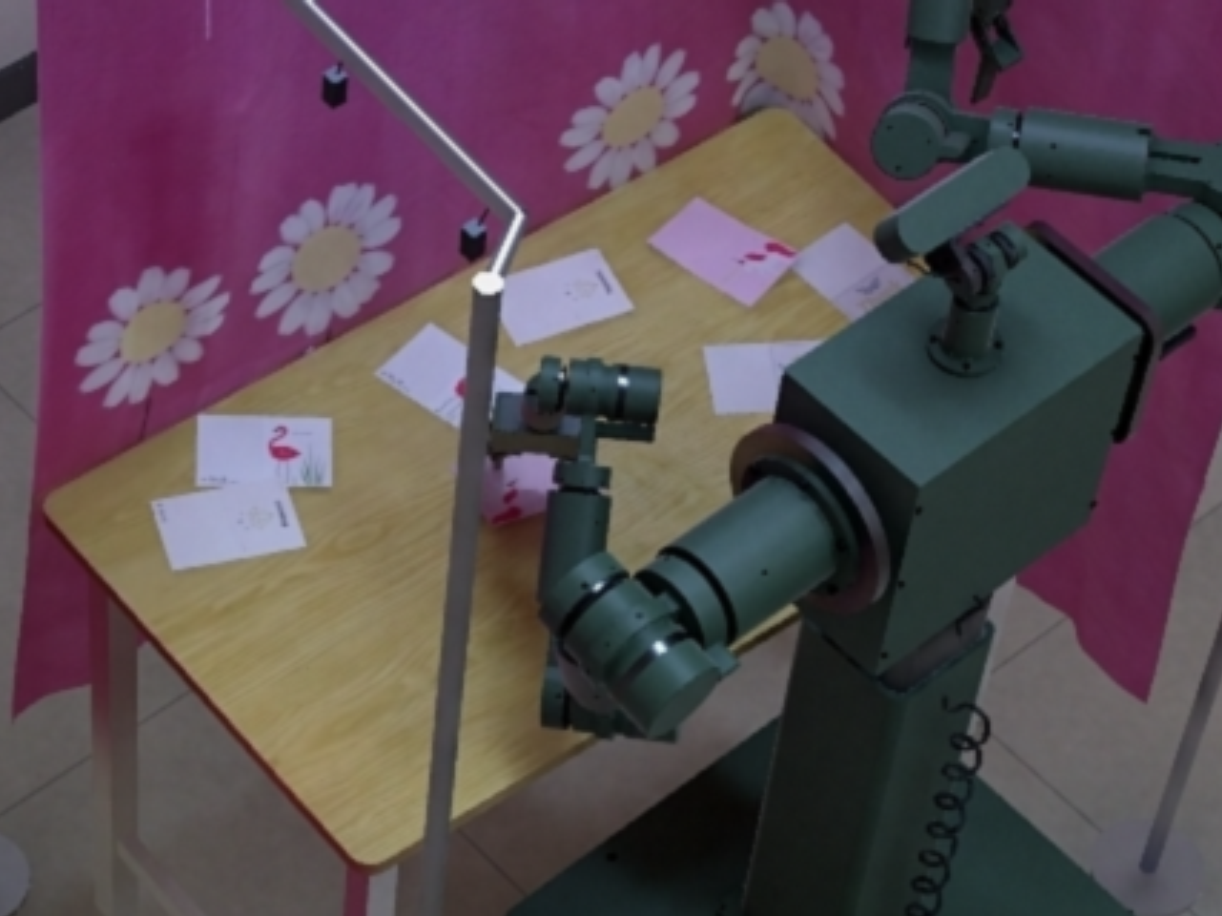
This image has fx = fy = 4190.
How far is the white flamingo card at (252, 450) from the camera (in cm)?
431.6
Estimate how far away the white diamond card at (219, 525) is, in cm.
434.4
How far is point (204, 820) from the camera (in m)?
4.96
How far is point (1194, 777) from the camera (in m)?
5.13
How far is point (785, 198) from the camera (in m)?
4.62
